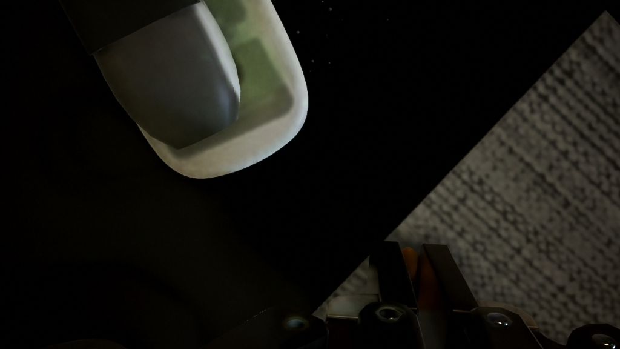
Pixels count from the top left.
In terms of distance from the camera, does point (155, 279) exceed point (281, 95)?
Yes
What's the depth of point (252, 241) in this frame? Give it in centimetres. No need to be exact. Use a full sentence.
The range from the camera to point (252, 241) is 18cm.
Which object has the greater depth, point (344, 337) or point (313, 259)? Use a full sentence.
When point (344, 337) and point (313, 259) are compared by camera distance, the farther is point (313, 259).
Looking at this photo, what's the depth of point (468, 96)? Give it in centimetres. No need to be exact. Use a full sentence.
In this image, the depth of point (468, 96) is roughly 17cm.
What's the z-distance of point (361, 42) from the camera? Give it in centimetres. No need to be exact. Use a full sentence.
The camera sees point (361, 42) at a depth of 17cm.
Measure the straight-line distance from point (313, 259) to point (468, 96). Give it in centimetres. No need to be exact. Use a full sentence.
The distance separating point (313, 259) and point (468, 96) is roughly 6cm.
